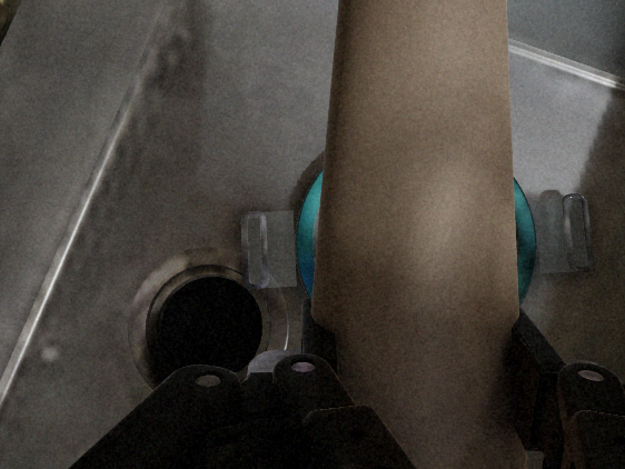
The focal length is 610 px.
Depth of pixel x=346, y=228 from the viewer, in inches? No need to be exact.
Close to 6 inches.
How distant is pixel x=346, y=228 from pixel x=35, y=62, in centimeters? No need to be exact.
Roughly 24 centimeters in a straight line.
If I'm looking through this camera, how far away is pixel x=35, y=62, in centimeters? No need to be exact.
Close to 31 centimeters.
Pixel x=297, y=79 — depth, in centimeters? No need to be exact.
42 centimeters from the camera.
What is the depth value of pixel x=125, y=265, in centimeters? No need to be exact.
Roughly 41 centimeters from the viewpoint.
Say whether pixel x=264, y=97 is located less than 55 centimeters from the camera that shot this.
yes
